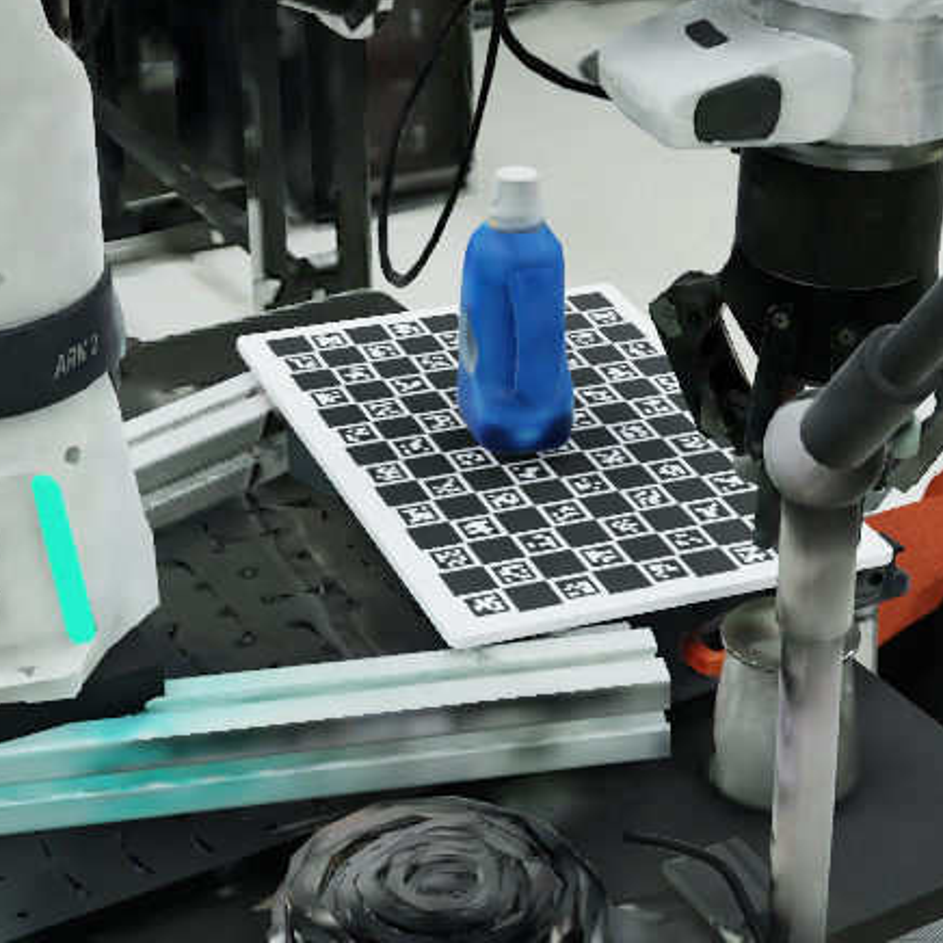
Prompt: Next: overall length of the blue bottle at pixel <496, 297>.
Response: In real life, the blue bottle at pixel <496, 297> is about 10.1 cm long.

